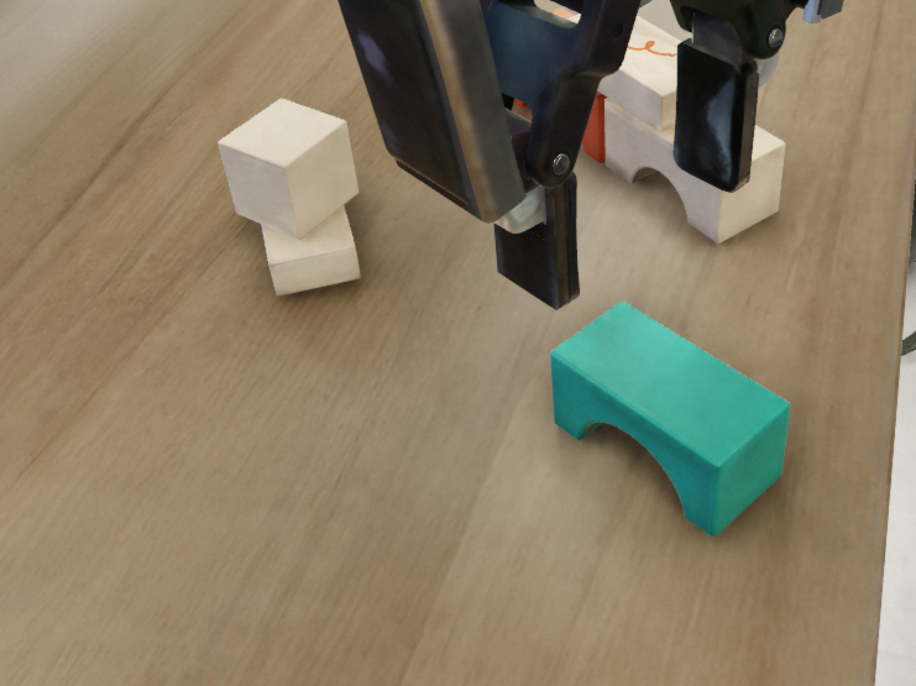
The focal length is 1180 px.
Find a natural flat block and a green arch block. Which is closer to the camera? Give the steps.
Natural flat block: at (323, 262), depth ~ 38.5 cm
Green arch block: at (720, 448), depth ~ 29.3 cm
Depths: 29.3 < 38.5
Closer: green arch block
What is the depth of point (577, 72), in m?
0.24
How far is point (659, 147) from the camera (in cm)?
40.2
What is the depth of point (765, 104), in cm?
46.4
